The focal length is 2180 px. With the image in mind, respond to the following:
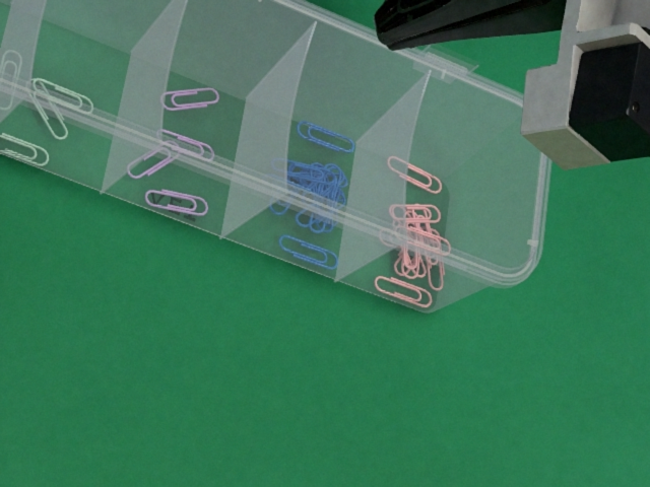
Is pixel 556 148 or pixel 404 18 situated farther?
pixel 404 18

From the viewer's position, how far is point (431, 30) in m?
0.824

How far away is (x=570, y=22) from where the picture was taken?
75.0 cm

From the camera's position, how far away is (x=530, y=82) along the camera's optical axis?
753 mm

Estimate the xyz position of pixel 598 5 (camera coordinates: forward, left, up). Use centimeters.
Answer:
(75.7, -9.5, 8.3)

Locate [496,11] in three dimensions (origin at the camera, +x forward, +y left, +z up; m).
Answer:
(0.808, -0.063, 0.086)

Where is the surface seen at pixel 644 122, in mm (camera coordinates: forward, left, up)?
(729, -107, 41)

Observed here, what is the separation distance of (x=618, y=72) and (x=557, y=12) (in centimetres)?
7.4

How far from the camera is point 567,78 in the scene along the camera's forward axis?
743mm

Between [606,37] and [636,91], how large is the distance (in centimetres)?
2.4

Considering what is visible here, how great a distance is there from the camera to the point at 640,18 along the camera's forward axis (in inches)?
29.66

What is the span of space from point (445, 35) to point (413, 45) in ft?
0.051

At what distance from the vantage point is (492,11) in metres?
0.810

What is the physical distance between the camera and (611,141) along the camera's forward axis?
74.0cm

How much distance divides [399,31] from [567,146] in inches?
4.11

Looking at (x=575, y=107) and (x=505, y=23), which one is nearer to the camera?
(x=575, y=107)

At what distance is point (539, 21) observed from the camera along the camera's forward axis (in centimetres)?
80.6

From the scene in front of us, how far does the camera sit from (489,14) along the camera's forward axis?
2.657 feet

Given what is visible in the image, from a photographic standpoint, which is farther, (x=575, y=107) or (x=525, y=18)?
(x=525, y=18)
